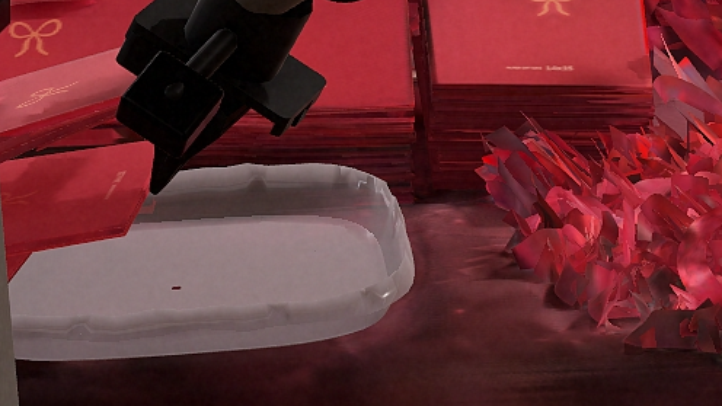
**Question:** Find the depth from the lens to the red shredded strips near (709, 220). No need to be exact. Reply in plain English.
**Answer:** Estimated at 198 centimeters.

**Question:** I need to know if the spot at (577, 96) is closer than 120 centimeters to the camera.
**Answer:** Nope

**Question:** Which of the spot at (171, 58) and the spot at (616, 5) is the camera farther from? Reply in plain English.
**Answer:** The spot at (616, 5) lies farther out.

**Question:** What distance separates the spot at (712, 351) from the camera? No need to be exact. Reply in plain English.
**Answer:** 187 centimeters, roughly.

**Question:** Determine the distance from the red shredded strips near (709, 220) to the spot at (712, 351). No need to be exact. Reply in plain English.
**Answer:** 13 centimeters or so.

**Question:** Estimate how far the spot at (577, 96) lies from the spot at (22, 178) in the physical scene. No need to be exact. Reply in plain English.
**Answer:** I get 33 centimeters.

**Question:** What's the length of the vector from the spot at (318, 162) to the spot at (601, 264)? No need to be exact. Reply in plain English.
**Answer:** roughly 22 centimeters

